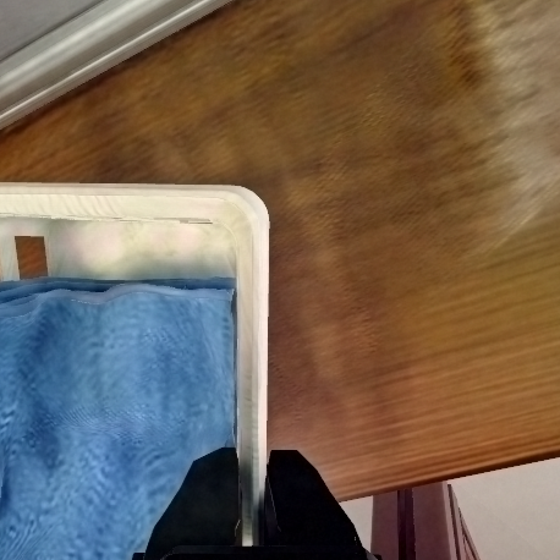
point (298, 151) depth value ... 19 cm
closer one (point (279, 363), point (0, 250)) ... Point (0, 250)
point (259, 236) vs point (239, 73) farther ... Point (239, 73)
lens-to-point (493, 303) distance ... 20 cm
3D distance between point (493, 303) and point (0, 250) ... 15 cm
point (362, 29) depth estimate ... 18 cm
